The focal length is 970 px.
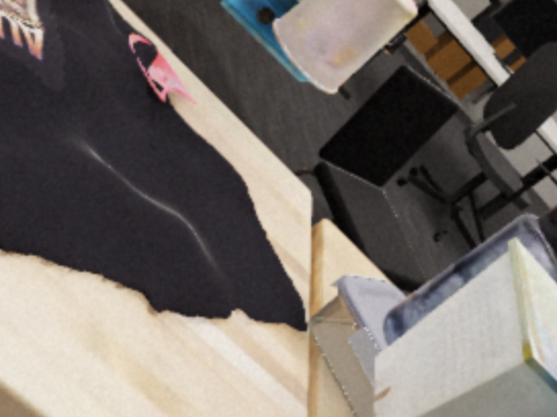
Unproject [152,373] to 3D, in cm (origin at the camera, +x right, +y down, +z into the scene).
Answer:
(-8.8, 11.6, 69.2)

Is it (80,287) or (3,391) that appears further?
(80,287)

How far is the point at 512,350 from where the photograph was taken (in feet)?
2.316

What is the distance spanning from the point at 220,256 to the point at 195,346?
0.436 ft

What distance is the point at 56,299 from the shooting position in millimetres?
657

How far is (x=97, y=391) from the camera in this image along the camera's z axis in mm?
632

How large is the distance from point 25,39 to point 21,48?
0.044 ft

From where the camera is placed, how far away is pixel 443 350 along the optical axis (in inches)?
30.49

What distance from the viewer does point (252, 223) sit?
38.11 inches

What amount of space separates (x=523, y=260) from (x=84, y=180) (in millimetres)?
348

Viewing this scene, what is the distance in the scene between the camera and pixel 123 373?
2.184 feet

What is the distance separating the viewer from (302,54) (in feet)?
3.172

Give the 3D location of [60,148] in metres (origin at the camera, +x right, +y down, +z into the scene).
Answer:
(-0.163, -0.046, 0.738)

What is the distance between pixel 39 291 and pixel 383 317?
38.0 centimetres

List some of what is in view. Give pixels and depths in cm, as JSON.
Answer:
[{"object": "off-white cup", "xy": [322, 29], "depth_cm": 95.6}]

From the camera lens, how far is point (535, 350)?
2.260 feet
